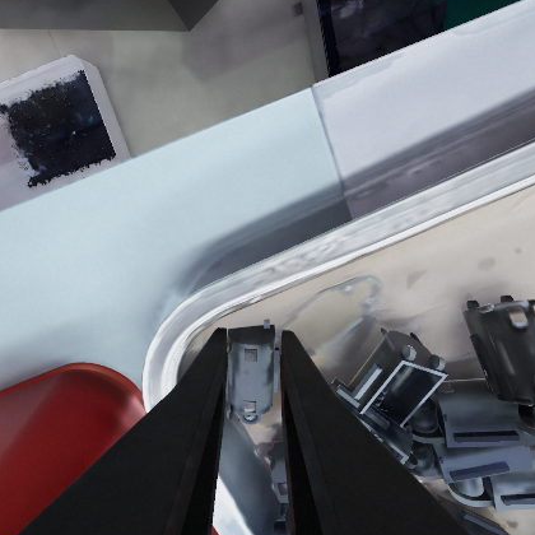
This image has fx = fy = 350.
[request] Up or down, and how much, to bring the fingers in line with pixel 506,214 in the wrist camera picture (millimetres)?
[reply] up 39
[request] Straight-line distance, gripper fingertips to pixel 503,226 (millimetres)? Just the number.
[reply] 80
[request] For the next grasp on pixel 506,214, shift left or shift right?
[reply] right
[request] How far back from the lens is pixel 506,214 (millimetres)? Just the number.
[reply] 99
